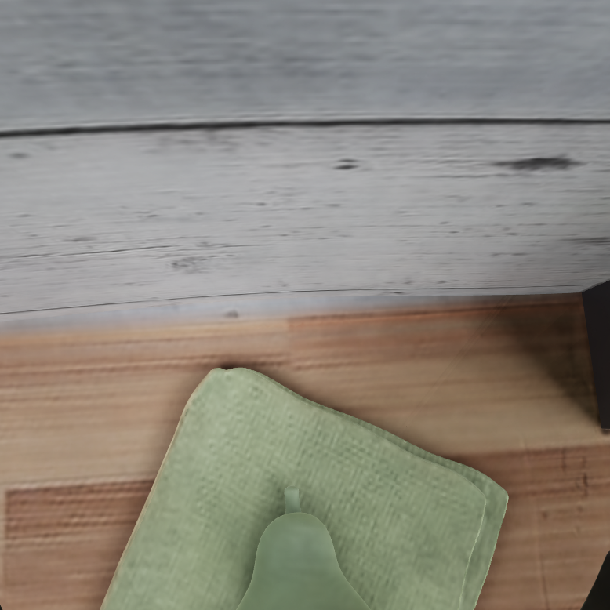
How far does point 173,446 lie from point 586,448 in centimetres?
13.2

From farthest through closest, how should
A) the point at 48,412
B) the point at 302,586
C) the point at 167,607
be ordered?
the point at 48,412
the point at 167,607
the point at 302,586

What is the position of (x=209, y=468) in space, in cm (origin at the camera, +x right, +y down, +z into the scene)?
(-2.8, 4.9, 17.1)

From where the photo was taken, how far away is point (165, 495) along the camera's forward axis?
0.558 feet

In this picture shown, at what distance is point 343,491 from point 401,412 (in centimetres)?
3.2

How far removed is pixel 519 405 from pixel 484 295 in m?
0.038

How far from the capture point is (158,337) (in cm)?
19.0

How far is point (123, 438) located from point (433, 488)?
9.8 centimetres

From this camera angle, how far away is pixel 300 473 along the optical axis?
0.173m

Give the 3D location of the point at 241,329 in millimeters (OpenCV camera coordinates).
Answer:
(-21, 8, 190)

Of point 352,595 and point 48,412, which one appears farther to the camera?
point 48,412

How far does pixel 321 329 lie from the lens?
0.624 feet

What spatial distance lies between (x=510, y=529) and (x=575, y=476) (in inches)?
1.09

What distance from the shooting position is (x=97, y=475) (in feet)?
0.595

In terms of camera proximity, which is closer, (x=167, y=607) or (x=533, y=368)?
(x=167, y=607)

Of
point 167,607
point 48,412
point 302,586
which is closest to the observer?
point 302,586

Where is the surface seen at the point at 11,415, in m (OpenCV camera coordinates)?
(-0.092, 0.035, 0.185)

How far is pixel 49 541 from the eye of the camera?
0.178 metres

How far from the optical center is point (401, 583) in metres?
0.167

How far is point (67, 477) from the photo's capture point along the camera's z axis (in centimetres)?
18.1

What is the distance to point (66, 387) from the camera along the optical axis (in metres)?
0.186

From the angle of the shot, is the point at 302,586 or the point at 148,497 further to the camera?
the point at 148,497

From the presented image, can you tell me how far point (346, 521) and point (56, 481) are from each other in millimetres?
91
